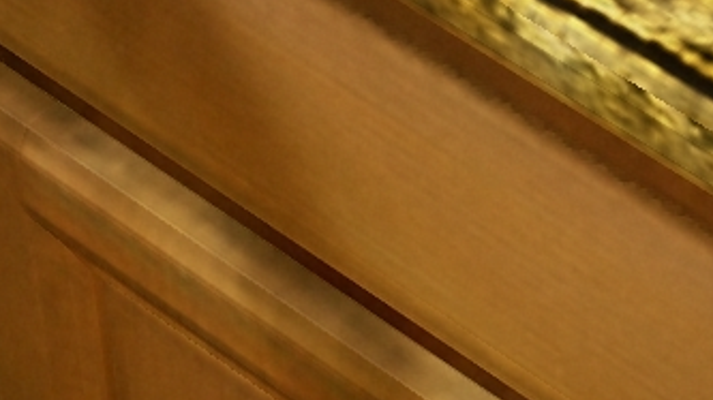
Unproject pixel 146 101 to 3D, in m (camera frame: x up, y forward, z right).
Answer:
(0.027, 0.854, -0.058)

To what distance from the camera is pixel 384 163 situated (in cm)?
78.7

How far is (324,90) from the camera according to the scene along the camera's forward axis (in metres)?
0.784

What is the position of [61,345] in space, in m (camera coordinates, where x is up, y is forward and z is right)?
(-0.047, 1.005, -0.096)

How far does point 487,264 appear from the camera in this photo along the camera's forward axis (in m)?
0.784

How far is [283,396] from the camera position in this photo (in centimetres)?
91.9

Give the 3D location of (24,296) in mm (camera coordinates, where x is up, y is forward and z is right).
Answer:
(-31, 995, -107)

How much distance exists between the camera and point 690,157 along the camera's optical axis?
64.6cm

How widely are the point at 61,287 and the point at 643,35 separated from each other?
37.1cm

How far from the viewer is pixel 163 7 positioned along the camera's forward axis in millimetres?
814

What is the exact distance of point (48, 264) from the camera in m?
0.971

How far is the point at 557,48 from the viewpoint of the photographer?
65.6 cm

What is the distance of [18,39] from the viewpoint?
2.898 ft

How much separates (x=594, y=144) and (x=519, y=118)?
2.3 cm
